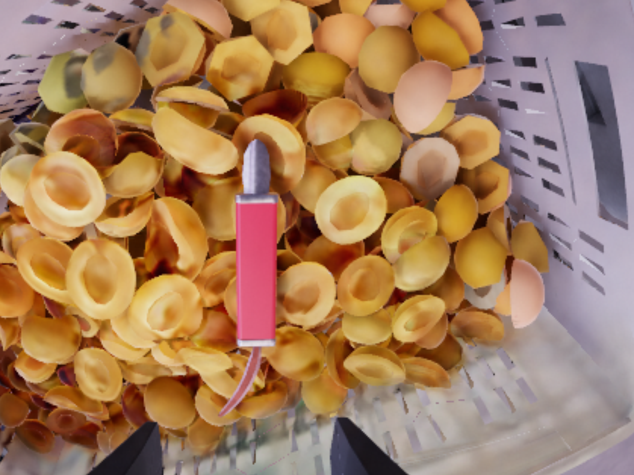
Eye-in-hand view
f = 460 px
Which one is closer up, the red handled pitting knife at (256,307) or the spot at pixel (465,276)?
red handled pitting knife at (256,307)

Depth reading at the spot at pixel (165,391)? I need it in millimetres. Leave out the unit.
338

Can you measure the spot at pixel (465,276) to the red handled pitting knife at (256,307)? I need it in millimetres. Leave out the unit.
153

